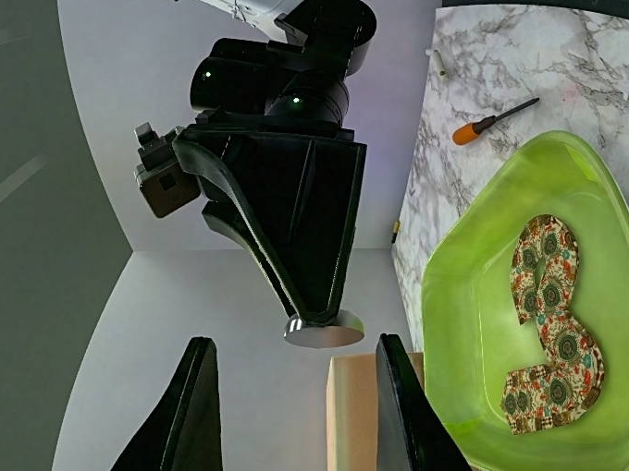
Operator: Would you need to slide right to line up with the green tray at (488, 346)?
[A] No [B] Yes
Robot: [B] Yes
Operator: Determine whether the gripper is lined up with the spot at (326, 249) to a tolerance of 2 cm.
[A] Yes [B] No
Robot: [B] No
Operator: Lateral offset, tool tip to the patterned curvy slab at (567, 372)?
[A] left by 24.5 cm [B] right by 24.5 cm
Robot: [B] right by 24.5 cm
Operator: In gripper-forward terms, how far away is the spot at (326, 249) from the tips?
[A] 3.0 cm [B] 1.2 cm [C] 4.7 cm [D] 1.9 cm
Robot: [A] 3.0 cm
Operator: What is the current distance between the fingertips and the spot at (589, 329)?
[A] 26.2 cm [B] 7.0 cm [C] 16.9 cm [D] 10.9 cm
Robot: [A] 26.2 cm
Operator: Does the spot at (201, 90) appear on the right-hand side relative to the gripper?
[A] Yes [B] No
Robot: [B] No
